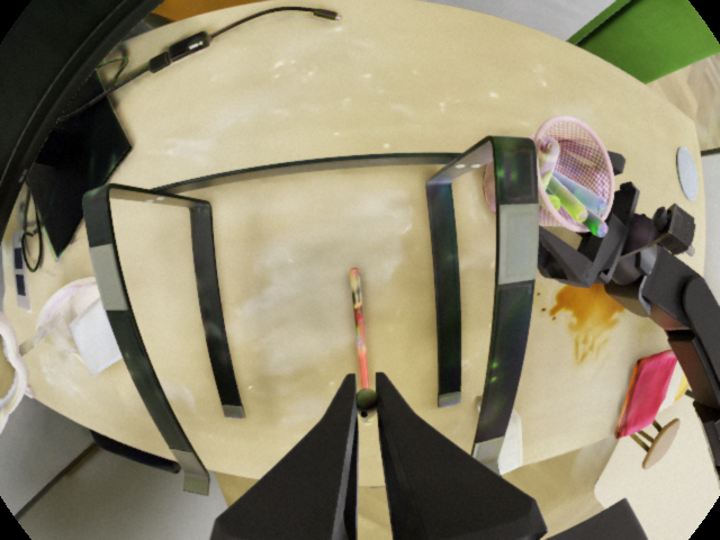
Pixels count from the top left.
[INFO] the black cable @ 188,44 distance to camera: 22.1 centimetres
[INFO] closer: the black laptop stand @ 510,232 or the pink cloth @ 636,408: The black laptop stand
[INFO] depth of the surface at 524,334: 14.9 centimetres
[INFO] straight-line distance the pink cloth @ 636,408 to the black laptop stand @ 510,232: 49.9 centimetres
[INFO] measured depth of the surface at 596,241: 18.8 centimetres
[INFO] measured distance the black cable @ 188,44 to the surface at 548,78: 42.2 centimetres
